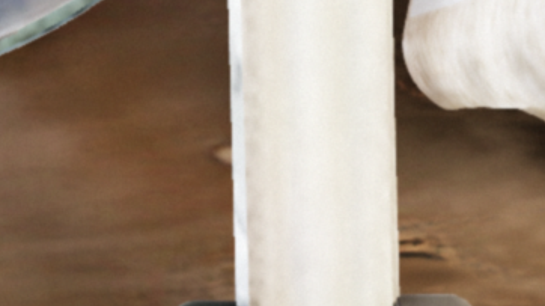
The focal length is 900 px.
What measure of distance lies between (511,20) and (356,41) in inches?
2.35

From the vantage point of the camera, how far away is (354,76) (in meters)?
0.070

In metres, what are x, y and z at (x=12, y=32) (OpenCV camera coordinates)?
(-0.044, -0.021, 0.153)

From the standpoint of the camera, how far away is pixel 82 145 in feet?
0.720

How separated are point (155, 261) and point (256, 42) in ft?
0.527

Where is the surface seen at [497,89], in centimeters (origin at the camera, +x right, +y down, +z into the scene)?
(3.5, -1.0, 14.1)

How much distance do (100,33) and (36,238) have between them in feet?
0.173

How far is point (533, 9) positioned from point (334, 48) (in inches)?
2.04

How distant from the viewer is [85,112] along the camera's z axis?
0.219 metres

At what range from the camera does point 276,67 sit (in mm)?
69

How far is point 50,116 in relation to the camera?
21.9 cm

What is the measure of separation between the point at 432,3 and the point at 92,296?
0.109 metres

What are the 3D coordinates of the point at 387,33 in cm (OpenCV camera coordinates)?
(0.9, -0.9, 6.9)

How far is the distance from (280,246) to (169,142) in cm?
15.1

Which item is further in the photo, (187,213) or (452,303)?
(187,213)

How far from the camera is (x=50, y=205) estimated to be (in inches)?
8.68

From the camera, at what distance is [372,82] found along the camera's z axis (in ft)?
0.228

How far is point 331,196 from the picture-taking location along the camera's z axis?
0.233 ft

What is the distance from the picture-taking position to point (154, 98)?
219 mm

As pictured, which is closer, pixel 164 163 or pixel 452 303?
pixel 452 303
